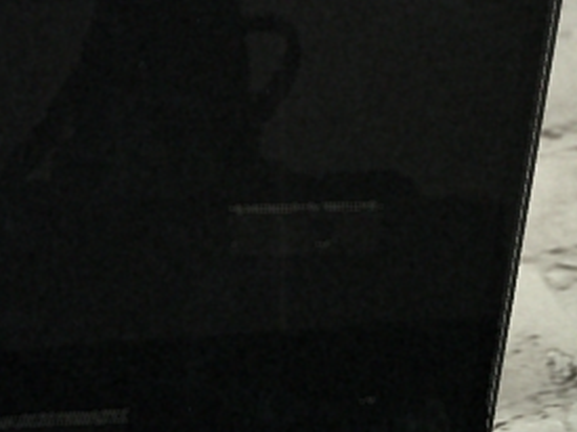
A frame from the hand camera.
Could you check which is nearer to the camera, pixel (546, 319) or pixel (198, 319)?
pixel (198, 319)
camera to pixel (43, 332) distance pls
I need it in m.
0.097
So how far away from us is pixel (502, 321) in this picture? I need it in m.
0.102
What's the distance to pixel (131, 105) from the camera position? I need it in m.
0.087
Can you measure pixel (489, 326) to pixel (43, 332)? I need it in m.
0.048
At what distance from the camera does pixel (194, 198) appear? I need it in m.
0.092
